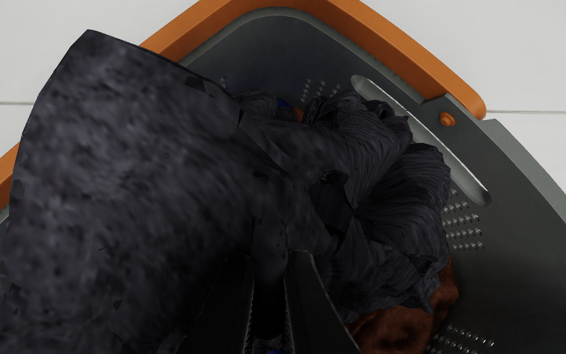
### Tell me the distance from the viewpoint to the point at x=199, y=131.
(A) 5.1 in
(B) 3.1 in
A

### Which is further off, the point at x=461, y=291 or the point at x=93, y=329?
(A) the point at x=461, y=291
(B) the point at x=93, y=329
A

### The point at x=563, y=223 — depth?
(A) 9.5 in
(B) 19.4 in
A

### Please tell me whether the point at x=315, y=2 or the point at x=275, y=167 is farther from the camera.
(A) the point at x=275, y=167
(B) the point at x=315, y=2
B

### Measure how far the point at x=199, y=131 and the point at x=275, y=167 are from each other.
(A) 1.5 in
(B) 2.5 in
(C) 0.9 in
C

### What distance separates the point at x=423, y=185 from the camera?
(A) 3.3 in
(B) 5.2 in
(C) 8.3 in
C

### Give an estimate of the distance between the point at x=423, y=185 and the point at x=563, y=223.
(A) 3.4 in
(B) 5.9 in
A

